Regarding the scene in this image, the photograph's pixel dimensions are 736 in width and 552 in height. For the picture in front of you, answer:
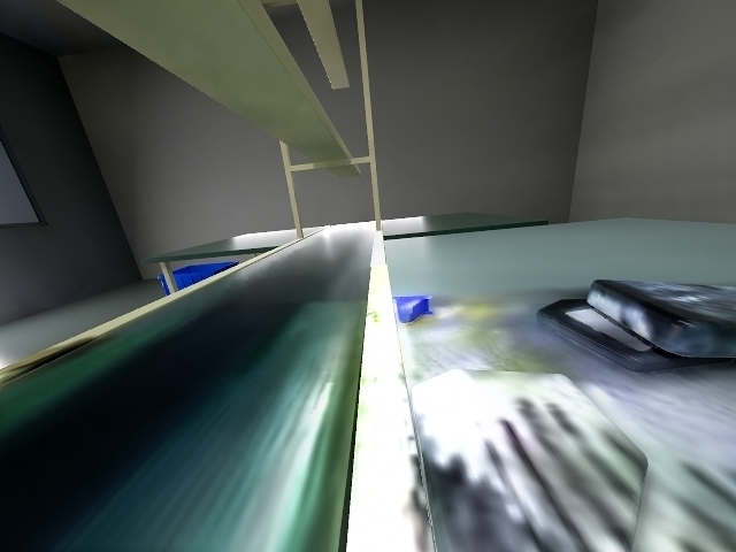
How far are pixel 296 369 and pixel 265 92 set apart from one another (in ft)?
1.869

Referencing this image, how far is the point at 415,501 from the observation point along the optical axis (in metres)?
0.131

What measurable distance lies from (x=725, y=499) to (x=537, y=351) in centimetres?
13.0

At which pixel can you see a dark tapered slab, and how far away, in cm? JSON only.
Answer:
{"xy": [687, 319], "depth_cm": 18.7}

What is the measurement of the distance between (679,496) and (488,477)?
97 millimetres

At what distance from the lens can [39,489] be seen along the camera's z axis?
0.166 meters

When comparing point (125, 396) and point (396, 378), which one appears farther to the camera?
point (125, 396)

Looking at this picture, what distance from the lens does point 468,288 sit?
0.432 m

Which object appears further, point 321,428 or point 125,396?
point 125,396

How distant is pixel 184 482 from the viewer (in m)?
0.161

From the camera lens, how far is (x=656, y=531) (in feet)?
0.374

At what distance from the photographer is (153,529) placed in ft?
0.451

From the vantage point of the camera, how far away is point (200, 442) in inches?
7.44

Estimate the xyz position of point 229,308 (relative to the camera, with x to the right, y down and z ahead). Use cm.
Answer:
(-26.6, 6.3, 46.2)

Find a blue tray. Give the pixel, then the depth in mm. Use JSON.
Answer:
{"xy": [406, 308], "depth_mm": 322}

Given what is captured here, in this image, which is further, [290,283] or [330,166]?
[330,166]

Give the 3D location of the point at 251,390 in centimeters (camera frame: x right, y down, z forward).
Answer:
(-11.6, 11.4, 23.9)

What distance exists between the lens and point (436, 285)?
459 millimetres

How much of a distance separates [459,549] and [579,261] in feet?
1.949
